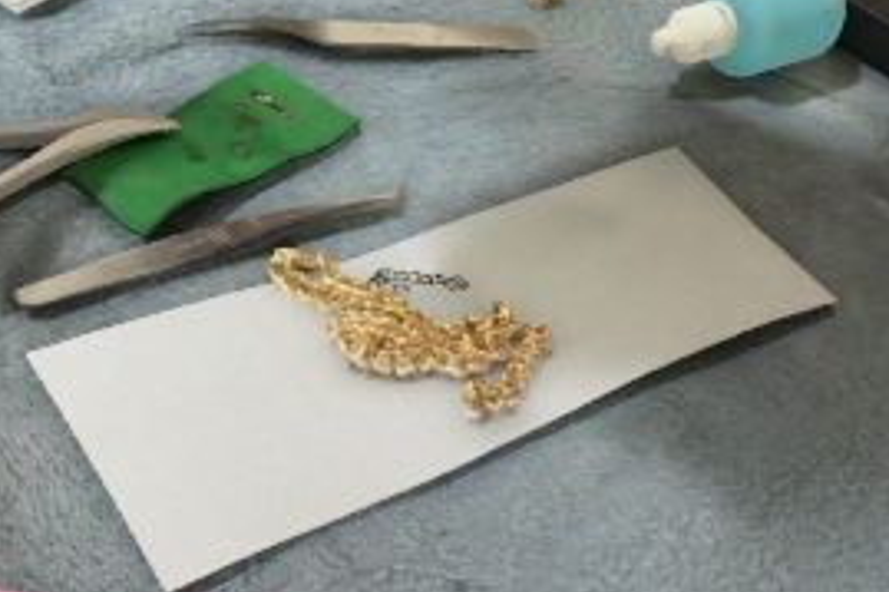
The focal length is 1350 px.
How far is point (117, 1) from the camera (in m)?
0.424
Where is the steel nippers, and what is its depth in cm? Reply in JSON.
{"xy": [100, 130], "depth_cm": 37.6}
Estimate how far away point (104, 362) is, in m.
0.330
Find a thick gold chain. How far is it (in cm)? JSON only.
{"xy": [457, 352], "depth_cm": 36.2}
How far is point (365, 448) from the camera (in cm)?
33.9
